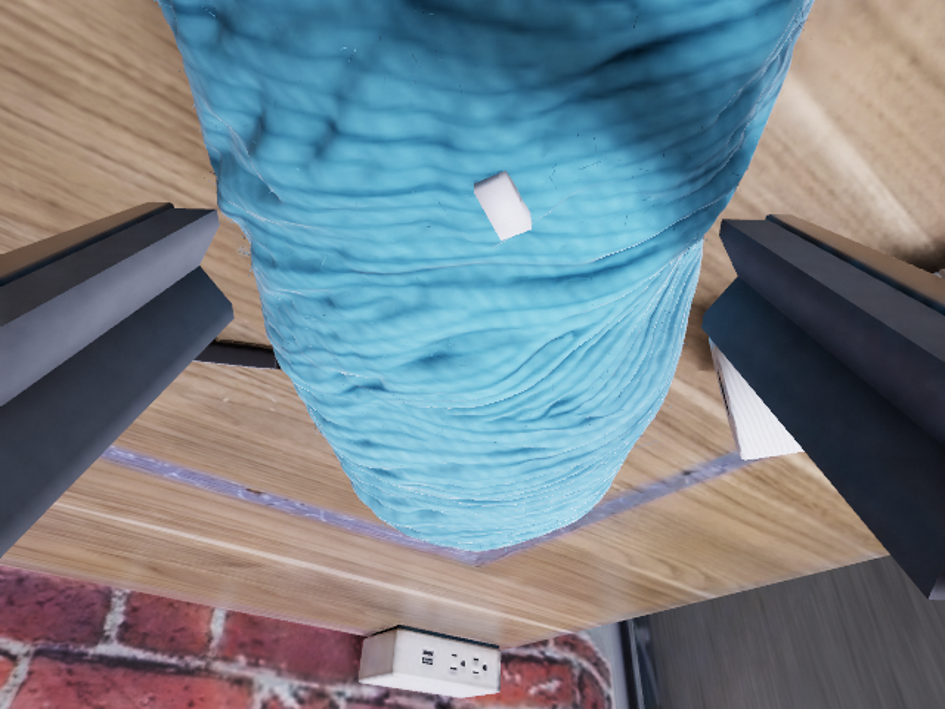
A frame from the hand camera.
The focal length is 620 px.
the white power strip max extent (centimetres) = 15.4
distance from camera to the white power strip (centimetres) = 65.5
